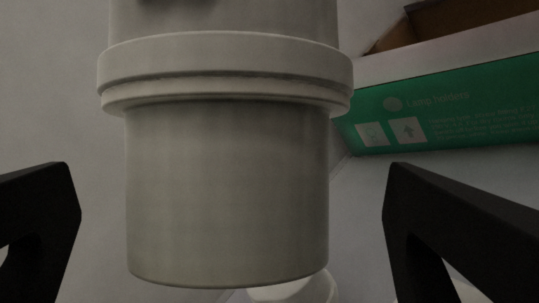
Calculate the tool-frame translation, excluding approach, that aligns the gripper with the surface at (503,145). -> The gripper should go 206 millimeters right and 122 millimeters down.
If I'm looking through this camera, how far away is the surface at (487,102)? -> Looks like 329 millimeters.
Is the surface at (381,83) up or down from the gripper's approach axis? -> Move down.
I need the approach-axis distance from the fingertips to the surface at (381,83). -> It's 286 millimeters.
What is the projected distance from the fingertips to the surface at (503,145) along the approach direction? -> The surface at (503,145): 234 millimeters.
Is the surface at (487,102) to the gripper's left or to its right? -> Easy: right.
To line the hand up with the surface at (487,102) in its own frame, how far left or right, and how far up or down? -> You'd move 183 millimeters right and 82 millimeters down.
